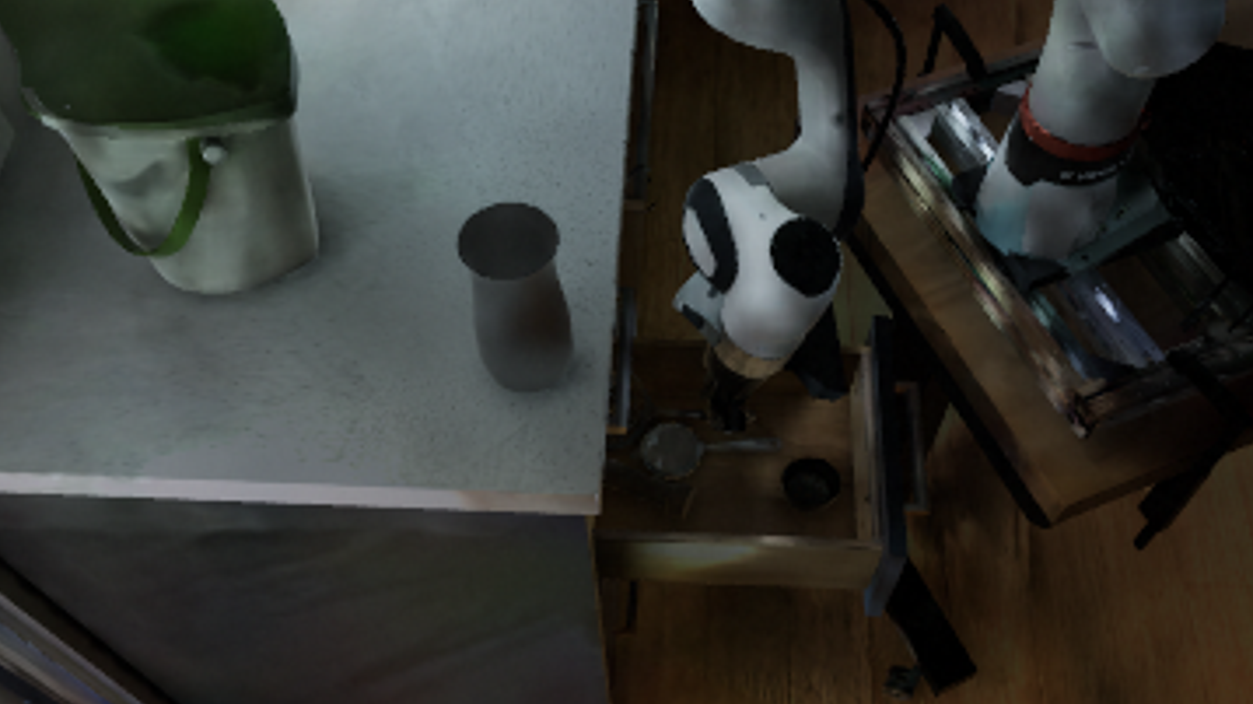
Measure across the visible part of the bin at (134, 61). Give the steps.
Actual size ~ 18.8 cm
Edge pixels: (69, 143), (295, 52)
Size in the image = sqrt((295 - 69)**2 + (143 - 52)**2) = 244 px
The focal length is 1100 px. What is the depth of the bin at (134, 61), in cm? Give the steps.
Depth = focal length * actual size / size in the image = 1100 * 18.8 / 244 = 84.8 cm
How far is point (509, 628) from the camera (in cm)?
128.5
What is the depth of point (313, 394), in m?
0.992
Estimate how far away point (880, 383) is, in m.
1.236
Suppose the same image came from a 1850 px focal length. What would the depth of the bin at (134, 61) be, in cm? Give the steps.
Depth = focal length * actual size / size in the image = 1850 * 18.8 / 244 = 142.5 cm
